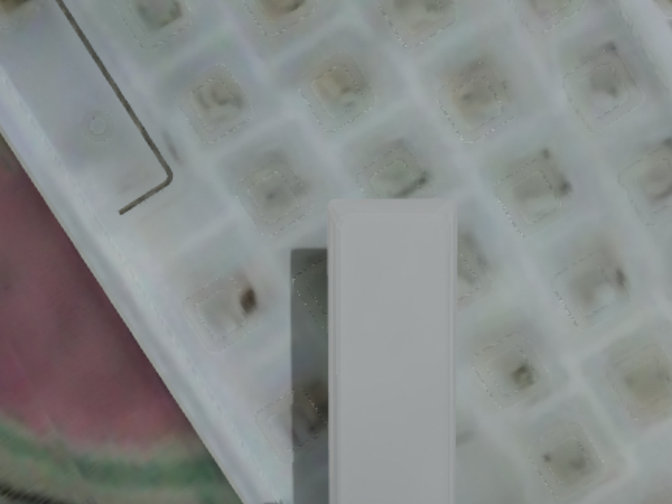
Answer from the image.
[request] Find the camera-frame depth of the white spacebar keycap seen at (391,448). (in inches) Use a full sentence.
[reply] The z-distance from the camera to the white spacebar keycap seen at (391,448) is 4.7 in.
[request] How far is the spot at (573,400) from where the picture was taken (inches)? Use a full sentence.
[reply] Relative to the camera, the spot at (573,400) sits at a depth of 6.8 in.
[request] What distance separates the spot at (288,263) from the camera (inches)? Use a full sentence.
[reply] The spot at (288,263) has a depth from the camera of 6.9 in.
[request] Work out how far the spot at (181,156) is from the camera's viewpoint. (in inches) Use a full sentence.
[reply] The distance from the camera to the spot at (181,156) is 6.9 in.
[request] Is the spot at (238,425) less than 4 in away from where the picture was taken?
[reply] No.
